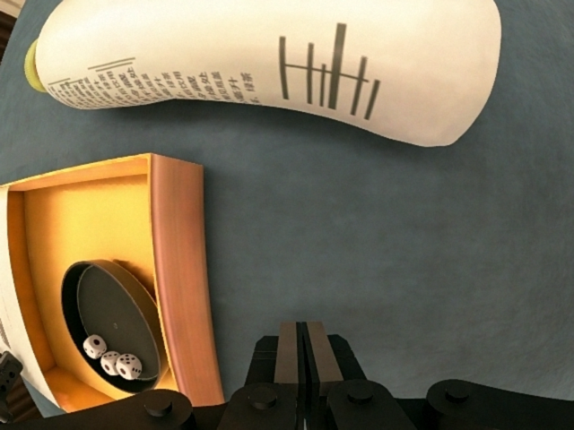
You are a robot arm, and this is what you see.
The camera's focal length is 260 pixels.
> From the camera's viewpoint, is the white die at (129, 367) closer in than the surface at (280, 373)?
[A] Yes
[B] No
B
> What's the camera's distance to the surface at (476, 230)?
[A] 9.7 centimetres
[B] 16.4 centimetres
A
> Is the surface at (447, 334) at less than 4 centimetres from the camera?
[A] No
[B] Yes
A
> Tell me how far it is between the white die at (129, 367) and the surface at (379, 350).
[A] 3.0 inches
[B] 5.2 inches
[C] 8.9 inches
B
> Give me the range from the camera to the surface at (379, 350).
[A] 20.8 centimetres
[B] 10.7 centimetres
B
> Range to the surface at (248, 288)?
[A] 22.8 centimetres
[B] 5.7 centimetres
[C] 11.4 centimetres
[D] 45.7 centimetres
C
